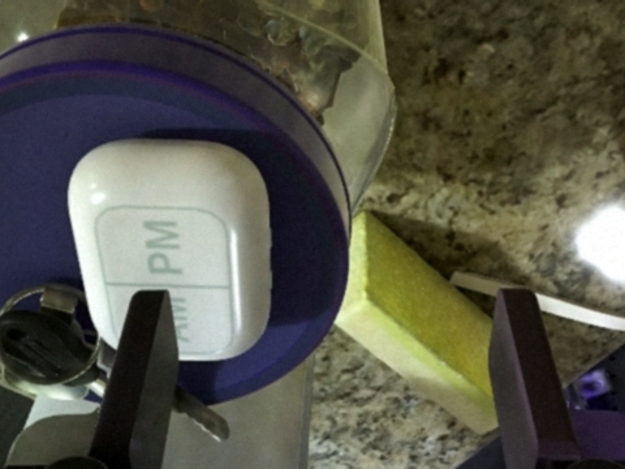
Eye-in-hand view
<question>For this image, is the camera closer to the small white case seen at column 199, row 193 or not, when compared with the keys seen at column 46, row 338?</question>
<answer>Yes</answer>
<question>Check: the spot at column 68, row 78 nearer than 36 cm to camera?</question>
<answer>Yes</answer>
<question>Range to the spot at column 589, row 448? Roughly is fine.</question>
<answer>~12 cm</answer>
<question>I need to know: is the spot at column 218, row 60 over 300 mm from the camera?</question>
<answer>No</answer>
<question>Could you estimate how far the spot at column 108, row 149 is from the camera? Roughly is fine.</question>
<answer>~17 cm</answer>
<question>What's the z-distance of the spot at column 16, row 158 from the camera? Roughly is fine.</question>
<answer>~18 cm</answer>
